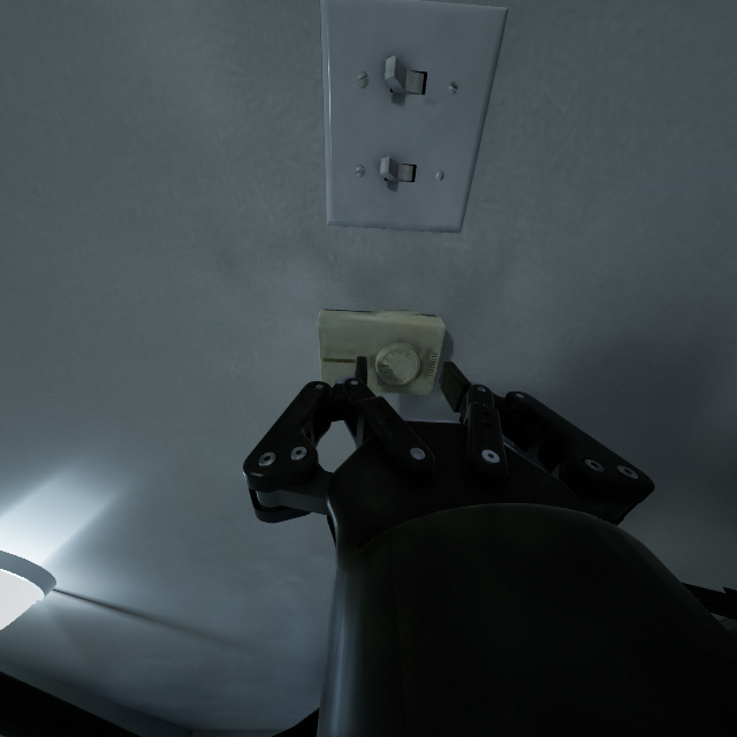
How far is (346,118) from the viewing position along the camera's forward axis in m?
0.149

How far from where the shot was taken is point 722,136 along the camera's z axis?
0.517 ft

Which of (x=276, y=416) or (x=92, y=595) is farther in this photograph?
(x=92, y=595)

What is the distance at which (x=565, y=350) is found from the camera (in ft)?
0.772

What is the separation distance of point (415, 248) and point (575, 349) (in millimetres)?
208

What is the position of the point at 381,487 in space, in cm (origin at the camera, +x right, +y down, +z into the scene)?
(0.4, 3.7, 6.8)

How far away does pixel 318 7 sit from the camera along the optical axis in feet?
0.427

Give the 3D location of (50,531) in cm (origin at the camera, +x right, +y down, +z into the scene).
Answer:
(-58.2, 29.8, 39.3)

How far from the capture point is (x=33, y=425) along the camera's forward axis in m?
0.278

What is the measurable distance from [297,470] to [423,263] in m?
0.193

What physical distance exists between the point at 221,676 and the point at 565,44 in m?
1.877

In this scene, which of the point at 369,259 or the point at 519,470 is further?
the point at 369,259

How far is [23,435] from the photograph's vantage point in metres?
0.286

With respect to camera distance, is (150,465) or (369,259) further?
(150,465)

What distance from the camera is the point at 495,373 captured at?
24.8 centimetres

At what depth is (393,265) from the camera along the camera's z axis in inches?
7.69

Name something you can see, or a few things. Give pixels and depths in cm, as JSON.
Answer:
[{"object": "thermostat dial", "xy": [404, 356], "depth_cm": 18.4}, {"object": "light switch plate", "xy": [378, 130], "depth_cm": 15.2}]

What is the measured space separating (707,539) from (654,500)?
23.1 centimetres
